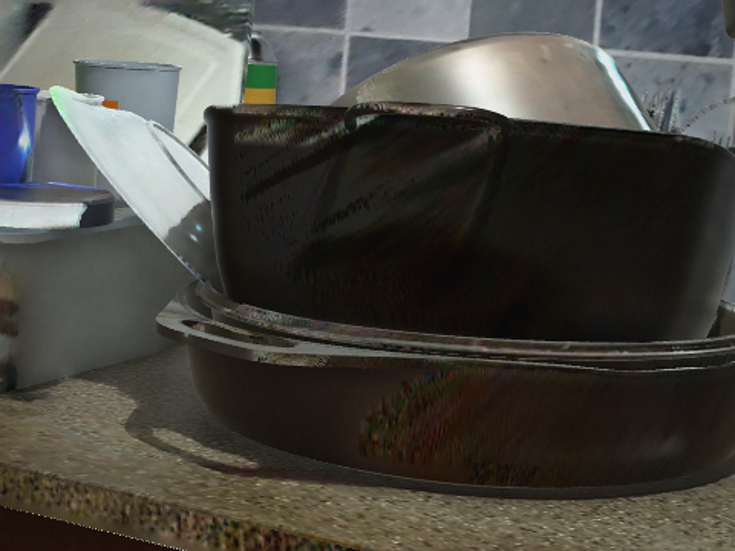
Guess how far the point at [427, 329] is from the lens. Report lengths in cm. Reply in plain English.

Depth: 84.3 centimeters.

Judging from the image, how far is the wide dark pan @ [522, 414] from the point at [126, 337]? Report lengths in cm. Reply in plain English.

Straight line: 35.2 centimeters.

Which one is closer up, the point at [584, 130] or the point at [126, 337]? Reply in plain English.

Going with the point at [584, 130].

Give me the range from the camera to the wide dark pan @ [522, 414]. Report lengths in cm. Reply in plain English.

Depth: 80.2 centimeters.

